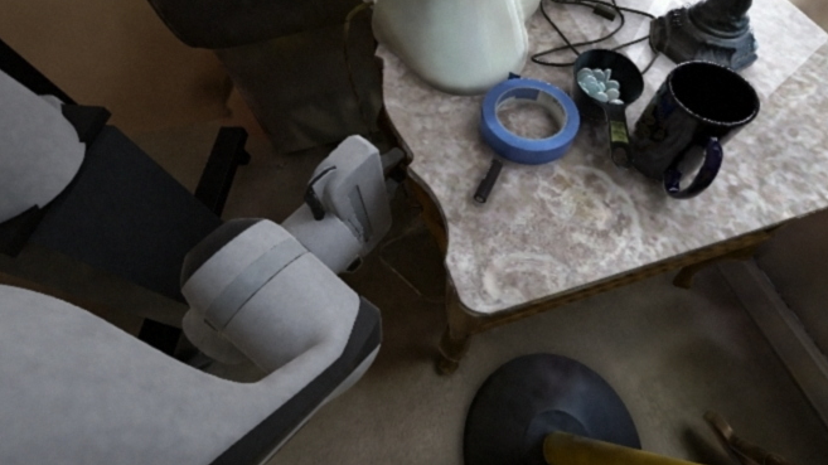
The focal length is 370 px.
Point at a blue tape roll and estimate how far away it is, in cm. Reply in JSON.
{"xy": [547, 96], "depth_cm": 42.9}
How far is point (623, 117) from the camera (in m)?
0.395
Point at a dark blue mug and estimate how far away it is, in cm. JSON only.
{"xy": [693, 129], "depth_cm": 33.0}
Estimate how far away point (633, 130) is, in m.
0.402
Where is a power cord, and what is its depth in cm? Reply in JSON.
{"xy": [608, 14], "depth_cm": 53.2}
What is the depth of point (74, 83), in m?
1.150
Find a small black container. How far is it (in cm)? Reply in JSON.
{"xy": [615, 124], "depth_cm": 39.1}
